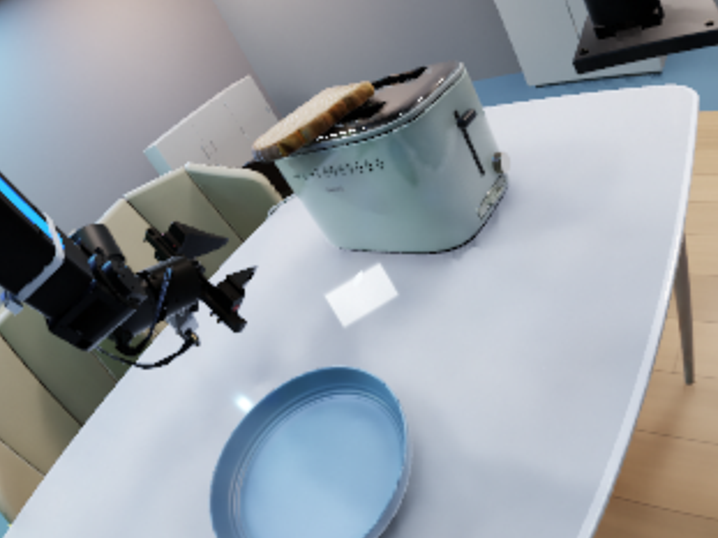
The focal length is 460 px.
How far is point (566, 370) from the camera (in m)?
0.355
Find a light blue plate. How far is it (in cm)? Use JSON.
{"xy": [324, 469], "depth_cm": 37.0}
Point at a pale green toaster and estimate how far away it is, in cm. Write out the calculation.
Location: (361, 199)
Edge pixels: (362, 104), (458, 249)
Apparent size = √((458 − 362)² + (249 − 104)²) = 174 px
Actual size ≈ 20.5 cm
Distance from the camera = focal length × actual size / apparent size = 460 × 20.5 / 174 = 54.2 cm
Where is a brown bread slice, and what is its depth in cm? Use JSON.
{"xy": [280, 146], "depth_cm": 48.9}
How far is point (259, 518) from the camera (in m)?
0.350
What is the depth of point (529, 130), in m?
0.716
